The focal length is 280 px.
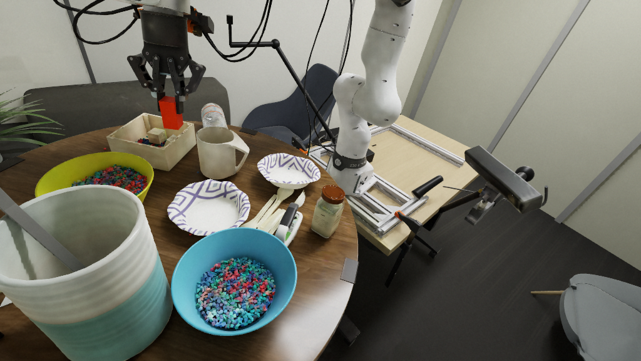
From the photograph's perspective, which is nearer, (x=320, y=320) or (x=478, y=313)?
(x=320, y=320)

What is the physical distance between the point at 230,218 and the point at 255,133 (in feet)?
1.148

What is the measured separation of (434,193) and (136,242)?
1.124 m

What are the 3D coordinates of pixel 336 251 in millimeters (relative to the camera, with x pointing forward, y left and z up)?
(561, -32, -139)

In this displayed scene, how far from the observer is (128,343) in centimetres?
34.7

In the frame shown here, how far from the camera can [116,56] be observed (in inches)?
59.62

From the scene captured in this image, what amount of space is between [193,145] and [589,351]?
1.839 metres

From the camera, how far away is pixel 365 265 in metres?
1.799

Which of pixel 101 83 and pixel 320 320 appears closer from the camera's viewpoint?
pixel 320 320

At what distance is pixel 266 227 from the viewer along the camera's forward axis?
562 mm

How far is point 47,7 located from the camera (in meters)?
1.273

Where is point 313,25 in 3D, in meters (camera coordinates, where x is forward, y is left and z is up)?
(2.108, 0.054, 1.152)

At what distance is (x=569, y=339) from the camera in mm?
1340

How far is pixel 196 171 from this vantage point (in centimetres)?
67.8

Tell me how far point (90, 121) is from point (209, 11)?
2.912ft

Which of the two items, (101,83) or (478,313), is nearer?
(101,83)

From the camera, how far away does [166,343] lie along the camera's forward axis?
39.0 centimetres

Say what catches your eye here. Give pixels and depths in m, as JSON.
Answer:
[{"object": "red block", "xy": [165, 103], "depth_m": 0.557}, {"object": "colored gravel", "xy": [220, 300], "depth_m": 0.429}, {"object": "yellow bowl", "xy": [84, 169], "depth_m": 0.560}, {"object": "off-white cup", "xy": [210, 144], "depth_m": 0.598}, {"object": "white patterned bowl", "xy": [219, 199], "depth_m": 0.615}, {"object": "spice jar", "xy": [323, 210], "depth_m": 0.541}]
